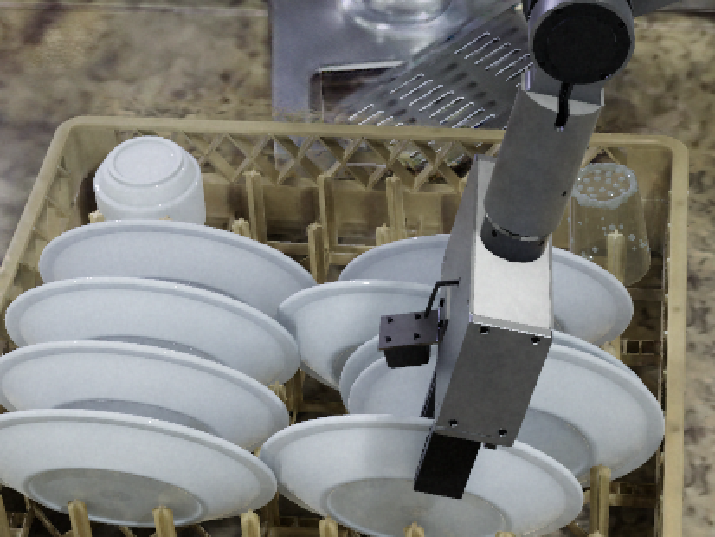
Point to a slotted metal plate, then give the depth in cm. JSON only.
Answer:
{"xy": [490, 90], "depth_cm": 158.3}

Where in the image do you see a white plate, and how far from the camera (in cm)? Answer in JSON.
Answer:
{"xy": [89, 446], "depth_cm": 112.2}

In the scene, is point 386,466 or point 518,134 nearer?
point 518,134

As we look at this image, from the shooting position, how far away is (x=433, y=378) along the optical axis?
3.582 ft

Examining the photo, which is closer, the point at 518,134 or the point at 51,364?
the point at 518,134

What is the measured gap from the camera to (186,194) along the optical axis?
1.429m

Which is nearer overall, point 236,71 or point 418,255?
point 418,255

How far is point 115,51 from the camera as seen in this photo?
173.0cm

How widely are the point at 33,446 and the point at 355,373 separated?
0.211m

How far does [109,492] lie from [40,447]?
0.070m

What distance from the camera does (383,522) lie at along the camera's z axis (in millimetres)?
1185

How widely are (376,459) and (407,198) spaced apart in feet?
1.363

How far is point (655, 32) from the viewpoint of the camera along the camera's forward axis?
1695 mm

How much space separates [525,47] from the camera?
162.3 cm

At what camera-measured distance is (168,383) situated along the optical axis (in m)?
1.165

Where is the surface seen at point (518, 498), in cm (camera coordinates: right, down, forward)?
(9.7, 13.8, 112.3)

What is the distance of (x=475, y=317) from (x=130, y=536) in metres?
0.428

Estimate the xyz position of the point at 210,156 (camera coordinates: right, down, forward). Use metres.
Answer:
(-0.117, -0.089, 1.484)

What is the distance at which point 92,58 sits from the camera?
172.5cm
